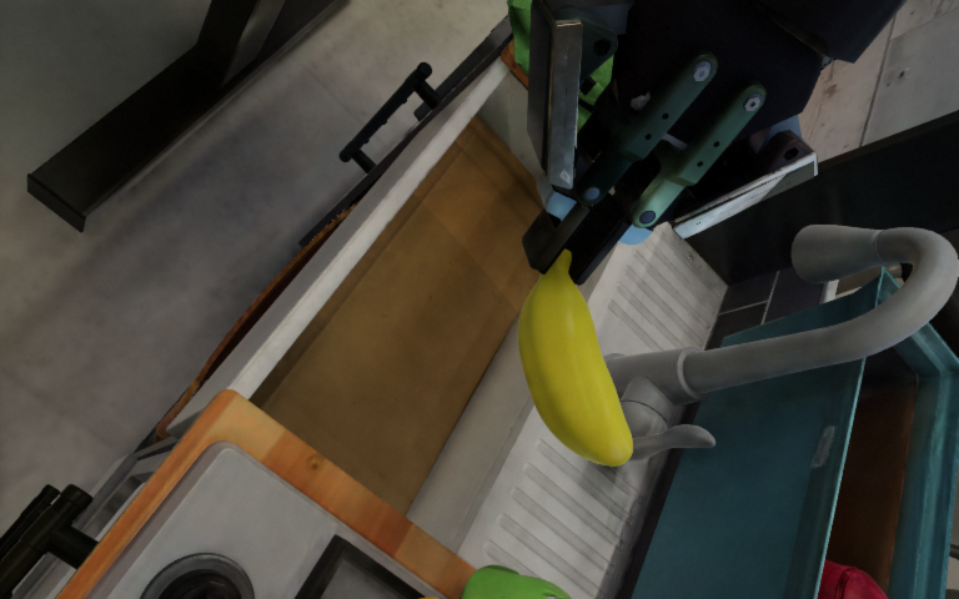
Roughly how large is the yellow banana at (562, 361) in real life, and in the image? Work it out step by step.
True size ≈ 8.0 cm
Opposite edges: (536, 281), (597, 464)
Size in the image = √((597 − 536)² + (464 − 281)²) = 193 px
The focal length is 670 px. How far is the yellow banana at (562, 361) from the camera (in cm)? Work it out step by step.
Distance from the camera = focal length × true size ÷ size in the image = 670 × 8.0 ÷ 193 = 27.8 cm
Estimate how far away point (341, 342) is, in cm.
46.5
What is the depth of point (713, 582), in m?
0.345
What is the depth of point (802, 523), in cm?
32.6
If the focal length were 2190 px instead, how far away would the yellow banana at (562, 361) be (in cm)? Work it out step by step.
Distance from the camera = focal length × true size ÷ size in the image = 2190 × 8.0 ÷ 193 = 90.8 cm
